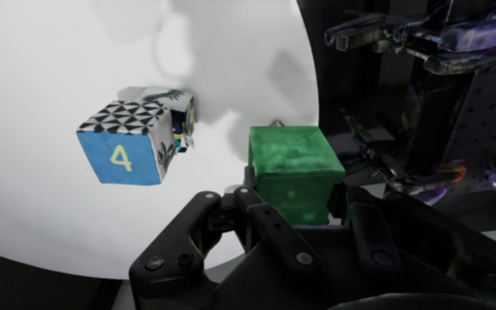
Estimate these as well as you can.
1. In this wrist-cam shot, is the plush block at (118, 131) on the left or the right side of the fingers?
Left, that's it.
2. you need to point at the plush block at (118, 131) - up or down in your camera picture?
Go up to aim at the plush block at (118, 131).
